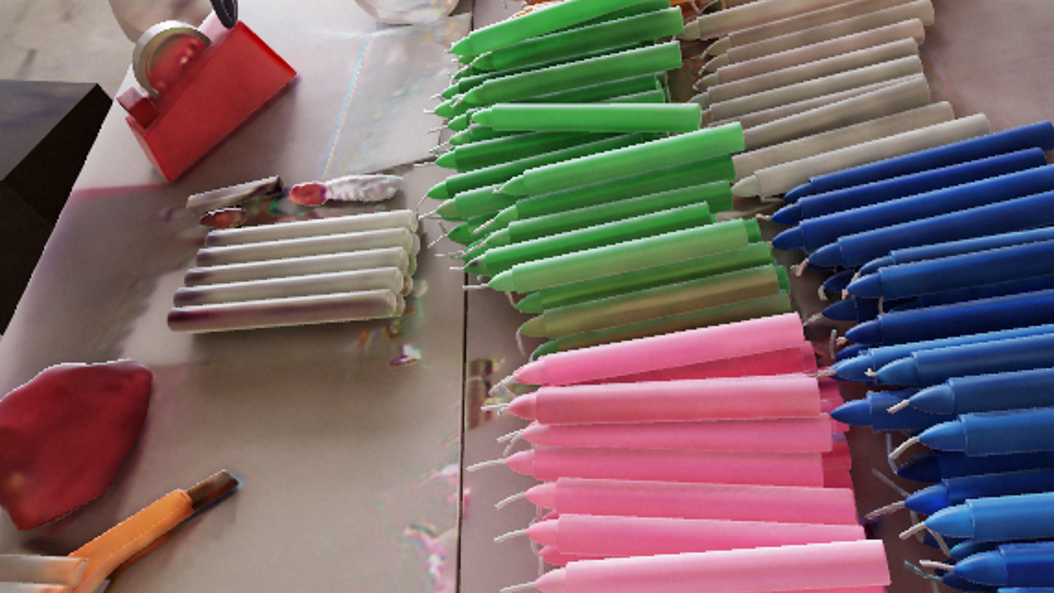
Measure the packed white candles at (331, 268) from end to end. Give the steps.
True span ≈ 23.1 cm
Edge pixels: (184, 281), (416, 262)
Apparent span = sqrt((416 - 184)^2 + (281 - 262)^2) = 233 px
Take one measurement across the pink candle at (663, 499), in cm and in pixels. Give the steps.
True span ≈ 20.4 cm
Edge pixels: (518, 494), (854, 507)
Apparent span = sqrt((854 - 518)^2 + (507 - 494)^2) = 336 px
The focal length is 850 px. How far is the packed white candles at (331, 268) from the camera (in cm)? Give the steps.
Depth = focal length * true span / apparent span = 850 * 23.1 / 233 = 84.3 cm
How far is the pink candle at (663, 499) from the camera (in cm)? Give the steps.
Depth = focal length * true span / apparent span = 850 * 20.4 / 336 = 51.6 cm
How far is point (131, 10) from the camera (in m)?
1.094
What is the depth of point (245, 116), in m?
1.025
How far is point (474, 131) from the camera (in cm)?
78.5
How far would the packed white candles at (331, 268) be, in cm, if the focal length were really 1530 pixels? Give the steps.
Depth = focal length * true span / apparent span = 1530 * 23.1 / 233 = 151.7 cm
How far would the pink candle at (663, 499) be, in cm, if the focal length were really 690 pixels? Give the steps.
Depth = focal length * true span / apparent span = 690 * 20.4 / 336 = 41.9 cm
